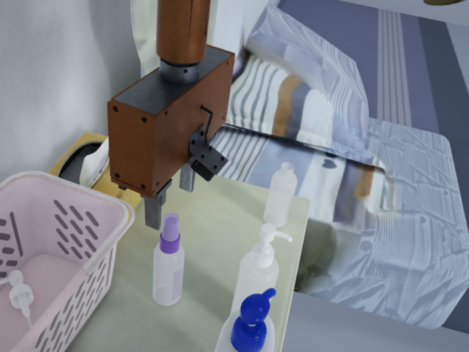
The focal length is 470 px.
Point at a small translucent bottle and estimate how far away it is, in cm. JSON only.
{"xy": [281, 206], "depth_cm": 72.3}
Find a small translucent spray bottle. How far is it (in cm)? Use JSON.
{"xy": [167, 287], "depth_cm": 58.8}
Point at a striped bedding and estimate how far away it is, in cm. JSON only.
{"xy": [272, 65], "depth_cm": 133.3}
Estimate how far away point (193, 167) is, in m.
0.47
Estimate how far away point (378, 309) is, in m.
1.01
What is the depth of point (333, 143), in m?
1.13
